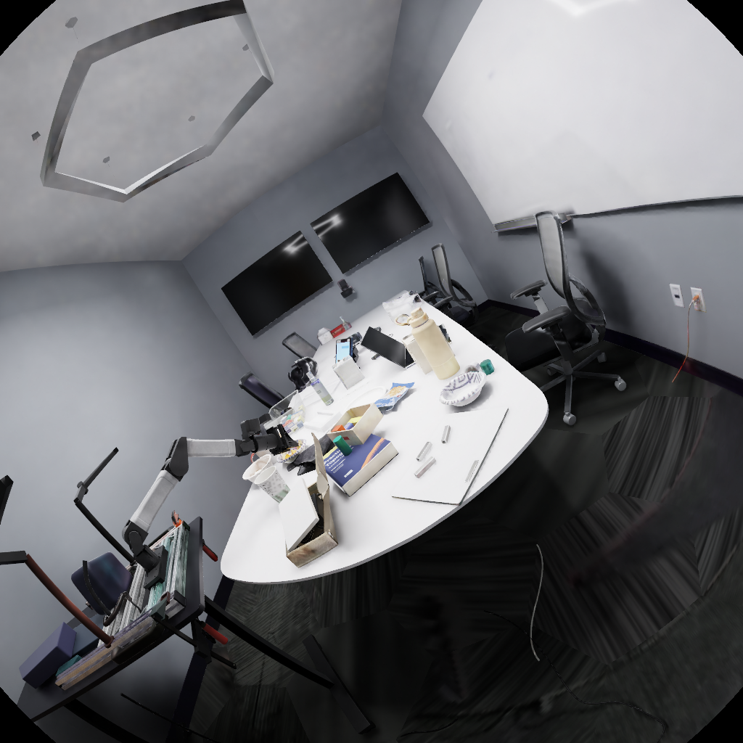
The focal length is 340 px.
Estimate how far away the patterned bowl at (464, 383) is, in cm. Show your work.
True size ≈ 15.2 cm
Opposite edges: (441, 403), (486, 375)
Size in pixels = √((486 − 441)² + (403 − 375)²) = 53 px
Depth = focal length × true size ÷ size in pixels = 340 × 15.2 ÷ 53 = 97.5 cm
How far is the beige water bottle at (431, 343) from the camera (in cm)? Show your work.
True size ≈ 25.3 cm
Opposite edges: (410, 316), (455, 374)
Size in pixels = √((455 − 410)² + (374 − 316)²) = 73 px
Depth = focal length × true size ÷ size in pixels = 340 × 25.3 ÷ 73 = 117.8 cm
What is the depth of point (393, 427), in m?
1.073
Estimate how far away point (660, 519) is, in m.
0.828
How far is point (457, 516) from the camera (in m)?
1.549
